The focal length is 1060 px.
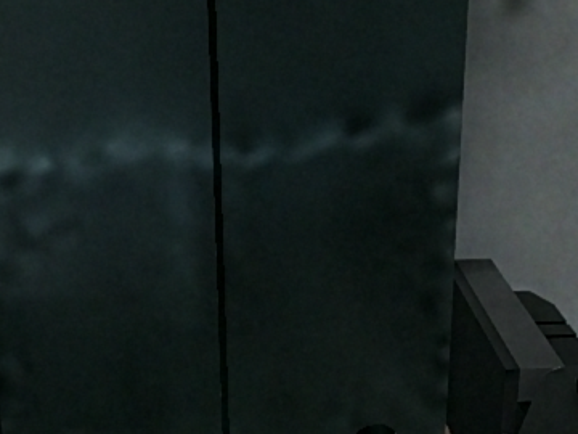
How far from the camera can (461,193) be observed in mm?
179

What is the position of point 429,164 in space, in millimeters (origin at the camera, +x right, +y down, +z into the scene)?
(18, -7, 136)

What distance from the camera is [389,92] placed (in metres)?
0.132

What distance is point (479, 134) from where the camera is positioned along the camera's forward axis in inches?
6.92

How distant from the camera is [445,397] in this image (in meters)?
0.147

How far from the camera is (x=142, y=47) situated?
0.423ft

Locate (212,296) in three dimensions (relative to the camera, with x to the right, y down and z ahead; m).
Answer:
(-0.010, 0.011, 0.140)

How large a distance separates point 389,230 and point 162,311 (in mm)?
32

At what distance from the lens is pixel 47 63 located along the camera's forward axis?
0.129m

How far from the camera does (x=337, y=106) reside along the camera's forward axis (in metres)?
0.133

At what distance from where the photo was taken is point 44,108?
130 millimetres

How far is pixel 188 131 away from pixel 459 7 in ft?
0.119

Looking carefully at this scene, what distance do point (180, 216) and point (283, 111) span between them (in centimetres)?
1.9

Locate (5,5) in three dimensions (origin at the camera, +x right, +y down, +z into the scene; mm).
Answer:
(-34, -25, 126)

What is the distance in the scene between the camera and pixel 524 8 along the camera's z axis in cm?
17.0

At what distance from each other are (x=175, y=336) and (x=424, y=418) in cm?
3.7
